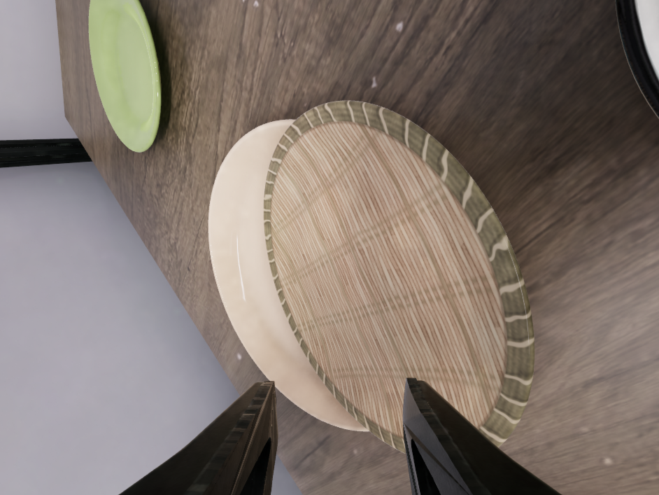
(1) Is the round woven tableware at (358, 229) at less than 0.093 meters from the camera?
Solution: no
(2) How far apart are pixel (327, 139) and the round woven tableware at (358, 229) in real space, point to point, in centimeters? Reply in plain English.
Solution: The segment joining pixel (327, 139) and the round woven tableware at (358, 229) has a length of 4.5 centimeters.
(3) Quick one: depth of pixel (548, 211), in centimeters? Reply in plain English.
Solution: Along the camera's viewing axis, pixel (548, 211) is 13.4 centimeters out.
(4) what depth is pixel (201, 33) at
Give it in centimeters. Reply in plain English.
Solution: Seen from the camera, pixel (201, 33) lies at a depth of 25.1 centimeters.
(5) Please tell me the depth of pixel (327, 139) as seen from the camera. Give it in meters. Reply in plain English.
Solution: From where the picture was taken, pixel (327, 139) is about 0.157 meters away.
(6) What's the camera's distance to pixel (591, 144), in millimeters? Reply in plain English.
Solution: Seen from the camera, pixel (591, 144) lies at a depth of 119 millimeters.
